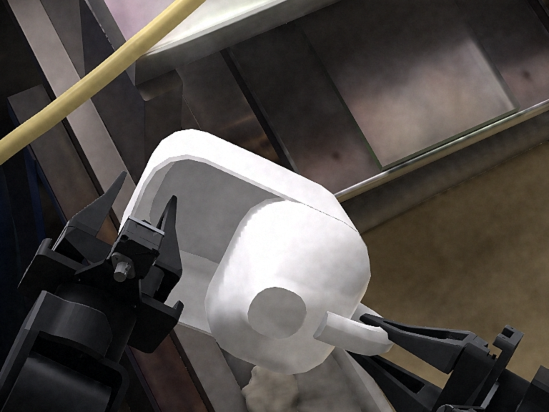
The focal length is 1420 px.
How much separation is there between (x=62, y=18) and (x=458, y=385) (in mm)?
822

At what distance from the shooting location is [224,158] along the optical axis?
102.3 centimetres

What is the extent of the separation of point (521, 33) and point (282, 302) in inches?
24.33

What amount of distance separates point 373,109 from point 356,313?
394mm

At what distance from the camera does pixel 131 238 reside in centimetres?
85.5

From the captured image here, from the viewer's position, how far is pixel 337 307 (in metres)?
0.943

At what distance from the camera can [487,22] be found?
1429 millimetres

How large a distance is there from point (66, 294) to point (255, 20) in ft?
1.568

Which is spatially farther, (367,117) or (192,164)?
(367,117)

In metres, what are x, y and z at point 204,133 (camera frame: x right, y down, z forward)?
(-0.054, -0.056, 1.096)

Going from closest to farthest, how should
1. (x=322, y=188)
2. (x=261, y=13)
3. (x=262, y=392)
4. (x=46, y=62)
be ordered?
(x=322, y=188)
(x=261, y=13)
(x=262, y=392)
(x=46, y=62)

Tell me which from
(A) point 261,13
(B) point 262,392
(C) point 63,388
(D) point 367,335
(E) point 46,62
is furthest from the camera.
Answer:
(E) point 46,62

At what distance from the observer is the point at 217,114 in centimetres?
157.3

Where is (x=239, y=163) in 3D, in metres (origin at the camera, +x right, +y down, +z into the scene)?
(-0.026, -0.031, 1.032)

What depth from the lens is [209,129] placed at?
1564 mm

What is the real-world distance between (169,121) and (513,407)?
1.850 ft

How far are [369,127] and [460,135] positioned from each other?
9.0 cm

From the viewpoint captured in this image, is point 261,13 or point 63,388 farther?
point 261,13

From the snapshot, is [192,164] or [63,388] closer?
[63,388]

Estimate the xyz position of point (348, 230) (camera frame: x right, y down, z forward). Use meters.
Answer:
(0.052, 0.017, 0.989)

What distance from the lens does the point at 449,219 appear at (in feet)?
4.826

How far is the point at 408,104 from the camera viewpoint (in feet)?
4.487

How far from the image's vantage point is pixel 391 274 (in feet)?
4.723
